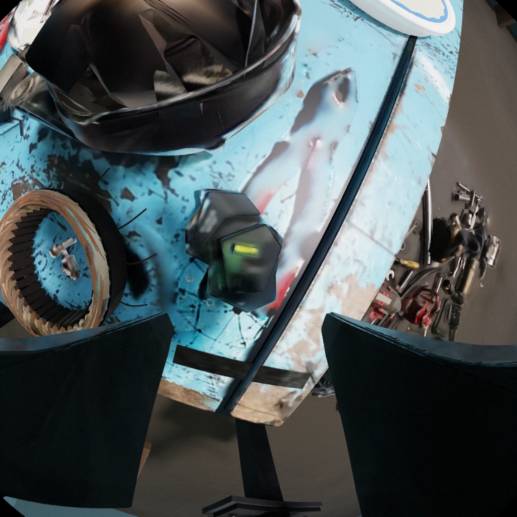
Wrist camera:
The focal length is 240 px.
- the black faceted block @ (x=246, y=274) distance from fingertips: 55 mm
- lateral correction for the copper wound stator ring @ (x=80, y=207): left by 98 mm
- the spot at pixel (x=18, y=238) fingertip range: 170 mm
- L/R of the dark grey flat strip @ (x=215, y=360) w.r.t. gripper: left
- forward gripper travel left to the dark grey flat strip @ (x=215, y=360): 31 mm
- remaining stroke from the jaw tips to the copper wound stator ring @ (x=80, y=207): 46 mm
